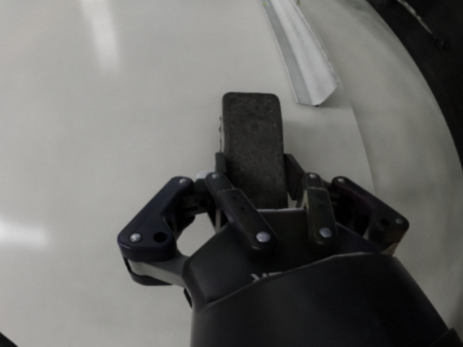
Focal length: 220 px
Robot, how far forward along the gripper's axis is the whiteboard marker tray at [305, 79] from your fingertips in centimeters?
14.4

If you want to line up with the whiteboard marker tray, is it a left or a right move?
right

